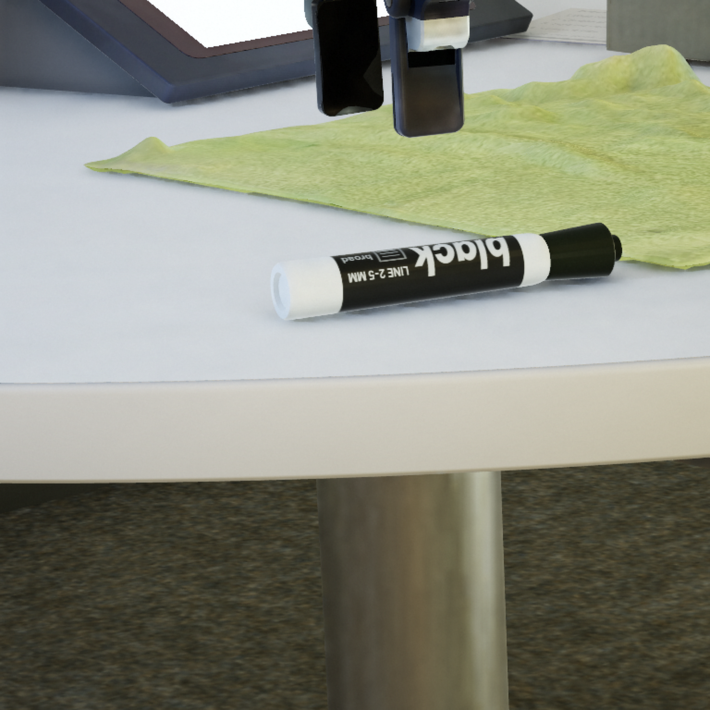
(1) What's the depth to the spot at pixel 642,264?
Solution: It's about 0.91 metres away.
(2) Kindly provide the distance between the spot at pixel 236,647 and the black whiteboard marker @ 315,295.
Solution: Somewhere around 1.90 metres.
(3) which is nearer, the spot at pixel 478,571 or the black whiteboard marker @ 315,295
Solution: Going with the black whiteboard marker @ 315,295.
